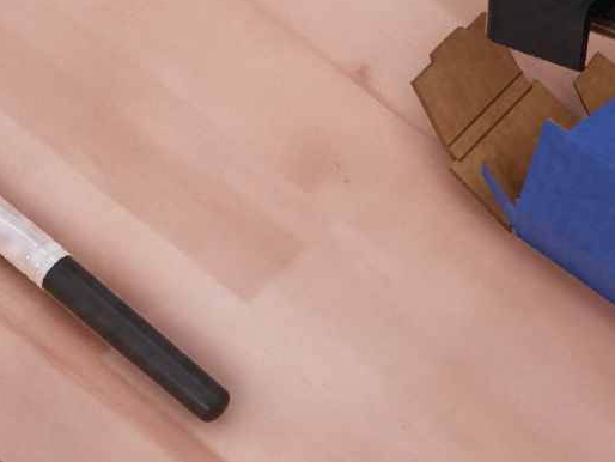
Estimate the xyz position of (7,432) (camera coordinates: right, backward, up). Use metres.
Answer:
(-0.086, -0.528, -0.058)

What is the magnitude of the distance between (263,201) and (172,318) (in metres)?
0.051

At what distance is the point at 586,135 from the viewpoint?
0.512 meters

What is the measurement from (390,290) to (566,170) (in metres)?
0.072

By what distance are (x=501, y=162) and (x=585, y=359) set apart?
0.229ft

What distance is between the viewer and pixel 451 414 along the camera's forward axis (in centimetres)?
54.5

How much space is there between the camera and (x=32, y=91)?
59.4 cm

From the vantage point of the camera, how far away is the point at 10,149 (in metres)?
0.581

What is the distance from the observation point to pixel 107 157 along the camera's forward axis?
58.3 cm

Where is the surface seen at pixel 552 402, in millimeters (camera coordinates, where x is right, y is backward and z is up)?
(73, -550, -51)

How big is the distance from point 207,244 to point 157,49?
7.7cm

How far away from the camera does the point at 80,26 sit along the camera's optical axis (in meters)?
0.610

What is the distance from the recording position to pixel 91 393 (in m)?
0.538

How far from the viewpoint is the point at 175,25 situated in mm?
614
